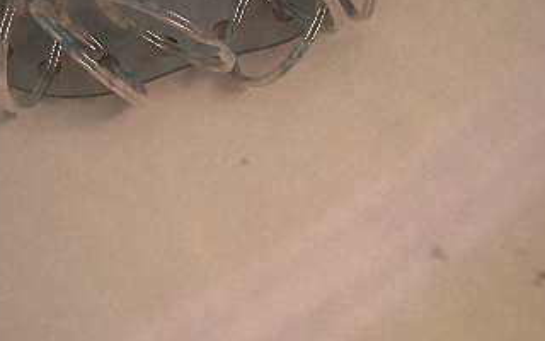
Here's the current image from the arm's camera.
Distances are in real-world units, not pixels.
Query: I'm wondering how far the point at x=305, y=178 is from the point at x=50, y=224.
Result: 3.9 centimetres.
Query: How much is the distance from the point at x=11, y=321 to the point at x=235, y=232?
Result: 3.5 centimetres.
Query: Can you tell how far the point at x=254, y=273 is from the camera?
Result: 20.9 centimetres.
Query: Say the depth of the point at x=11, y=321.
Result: 20.8 centimetres.
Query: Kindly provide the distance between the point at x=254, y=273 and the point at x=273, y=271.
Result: 0.3 centimetres.
